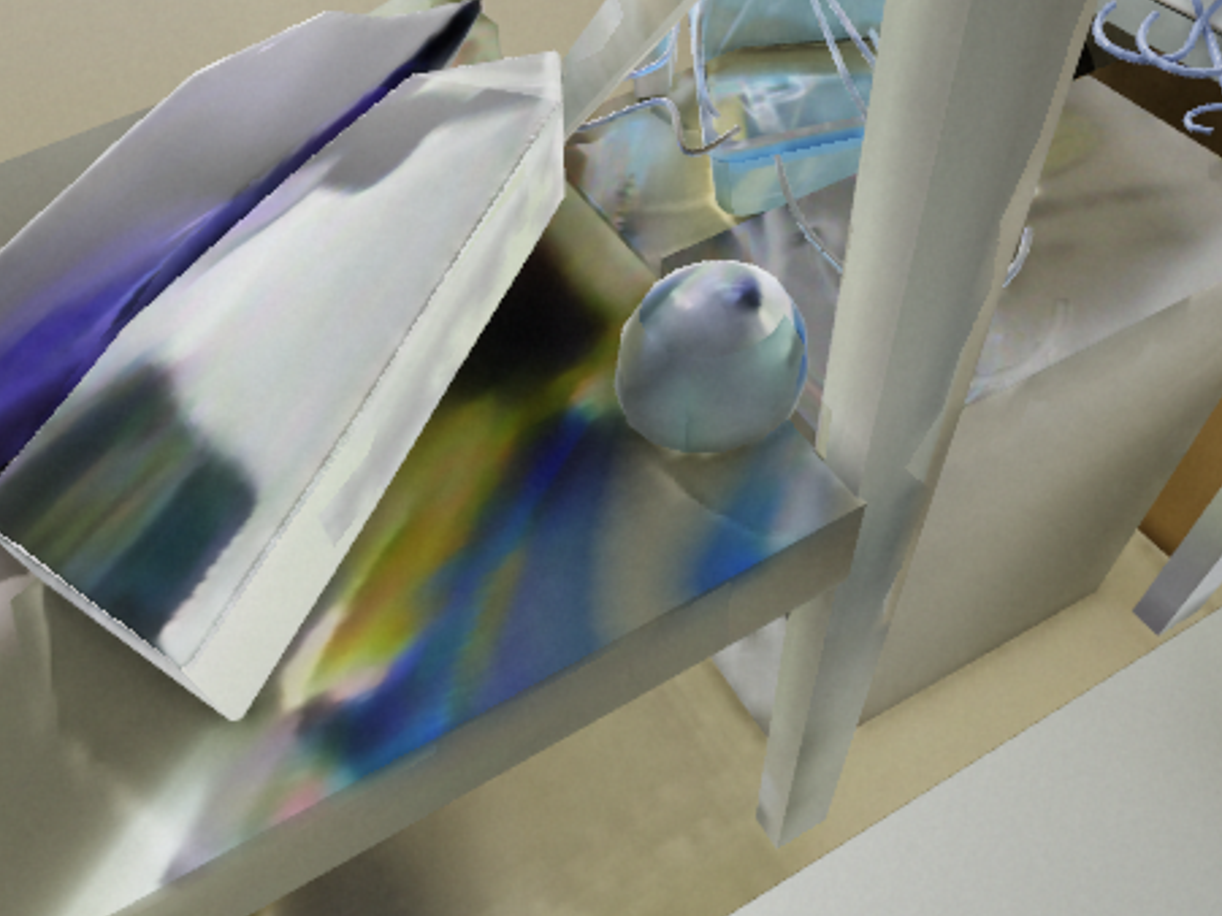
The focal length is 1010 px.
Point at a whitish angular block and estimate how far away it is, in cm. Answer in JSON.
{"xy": [191, 532], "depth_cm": 36.9}
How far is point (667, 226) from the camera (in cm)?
72.7
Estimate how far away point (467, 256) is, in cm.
42.1
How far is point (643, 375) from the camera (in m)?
0.429
